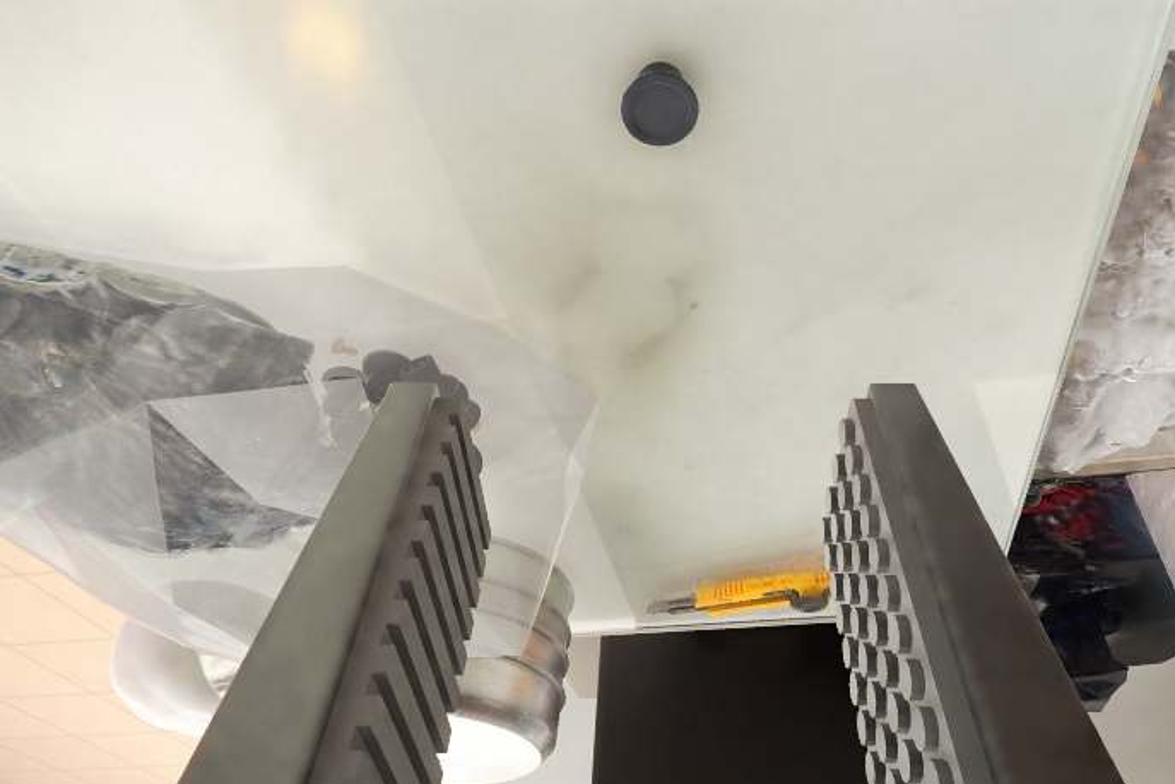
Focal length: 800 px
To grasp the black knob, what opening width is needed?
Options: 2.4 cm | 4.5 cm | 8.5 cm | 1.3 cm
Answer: 2.4 cm
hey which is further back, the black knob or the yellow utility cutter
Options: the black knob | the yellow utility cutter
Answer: the yellow utility cutter
